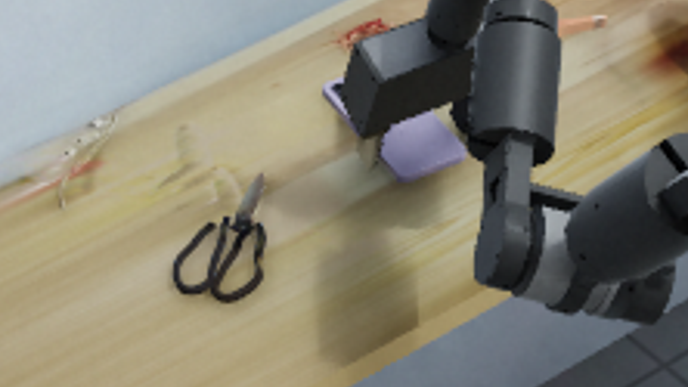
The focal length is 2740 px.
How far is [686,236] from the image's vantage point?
5.986ft

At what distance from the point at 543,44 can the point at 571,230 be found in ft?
0.582

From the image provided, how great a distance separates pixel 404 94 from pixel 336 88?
0.207 metres

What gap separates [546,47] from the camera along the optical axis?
6.752 ft

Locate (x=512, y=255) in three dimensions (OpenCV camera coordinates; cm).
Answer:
(12.2, 4.5, 198.2)

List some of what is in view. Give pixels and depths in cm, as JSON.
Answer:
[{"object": "scissors", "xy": [246, 215], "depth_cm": 233.2}]

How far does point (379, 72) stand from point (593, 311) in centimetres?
31.0

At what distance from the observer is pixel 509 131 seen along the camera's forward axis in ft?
6.640

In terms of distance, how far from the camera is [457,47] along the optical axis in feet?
7.336

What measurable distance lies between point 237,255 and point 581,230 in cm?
45.5

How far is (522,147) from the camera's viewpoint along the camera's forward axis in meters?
2.024

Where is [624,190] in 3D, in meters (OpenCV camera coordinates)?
(0.190, -0.002, 1.854)

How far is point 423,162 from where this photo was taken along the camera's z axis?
7.791 ft

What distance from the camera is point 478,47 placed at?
2.072 meters

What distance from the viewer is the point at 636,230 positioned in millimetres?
1852
